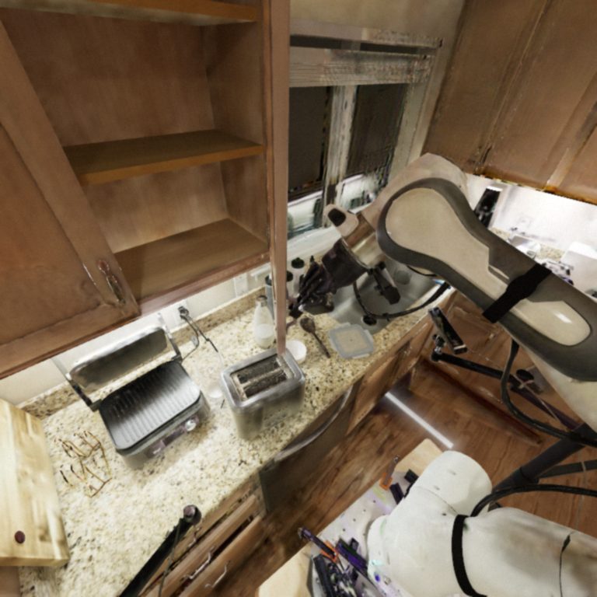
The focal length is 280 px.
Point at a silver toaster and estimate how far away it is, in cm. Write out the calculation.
Location: (267, 407)
Edges: (227, 407), (304, 374)
Apparent size = √((304 − 227)² + (407 − 374)²) = 84 px
Physical size ≈ 26.2 cm
Distance from the camera = focal length × physical size / apparent size = 280 × 26.2 / 84 = 87.3 cm
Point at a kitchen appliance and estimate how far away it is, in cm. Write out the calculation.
Location: (126, 413)
Edges: (109, 343), (166, 447)
Apparent size = √((166 − 109)² + (447 − 343)²) = 119 px
Physical size ≈ 37.7 cm
Distance from the camera = focal length × physical size / apparent size = 280 × 37.7 / 119 = 88.7 cm
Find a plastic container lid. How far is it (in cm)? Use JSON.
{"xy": [350, 350], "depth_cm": 123.5}
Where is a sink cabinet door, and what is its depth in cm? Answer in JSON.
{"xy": [385, 375], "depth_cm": 166.4}
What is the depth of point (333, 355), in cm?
122.6
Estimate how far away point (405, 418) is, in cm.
195.6
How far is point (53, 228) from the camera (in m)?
0.503
